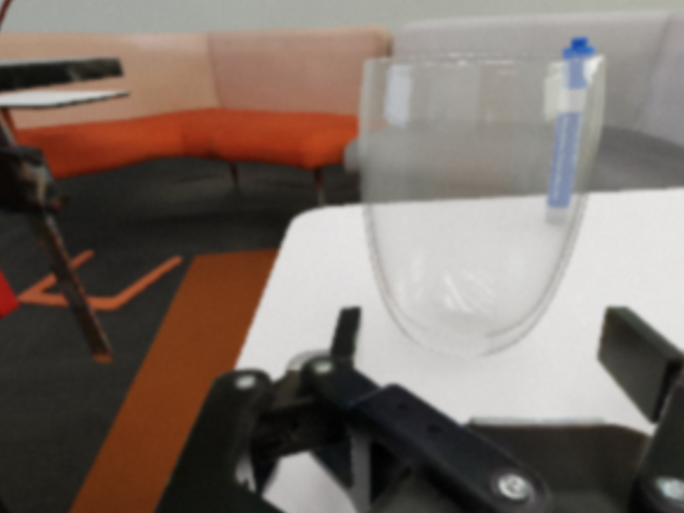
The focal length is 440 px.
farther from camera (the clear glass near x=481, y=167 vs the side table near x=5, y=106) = The side table.
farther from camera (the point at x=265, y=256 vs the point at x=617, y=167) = The point at x=265, y=256.
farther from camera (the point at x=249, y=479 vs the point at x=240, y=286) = The point at x=240, y=286.
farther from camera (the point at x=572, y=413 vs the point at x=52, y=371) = The point at x=52, y=371.
